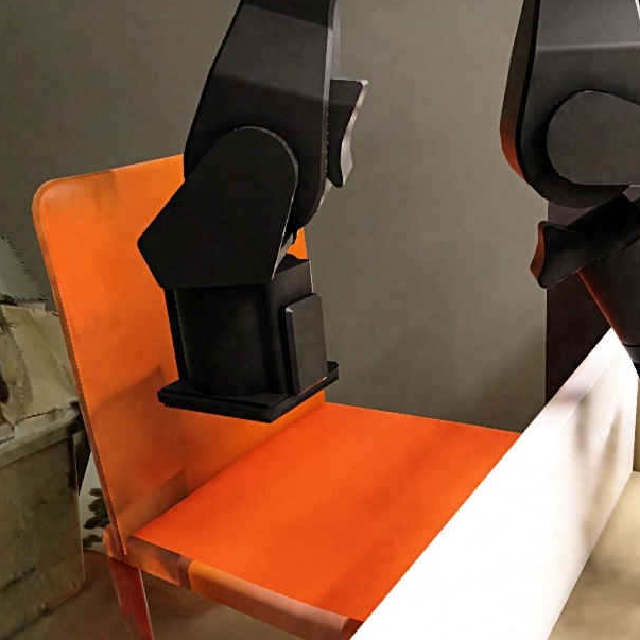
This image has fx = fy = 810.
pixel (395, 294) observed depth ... 200.7 cm
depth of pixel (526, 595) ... 34.7 cm
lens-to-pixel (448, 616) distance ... 26.7 cm
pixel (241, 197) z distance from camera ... 33.4 cm
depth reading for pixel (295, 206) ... 33.9 cm
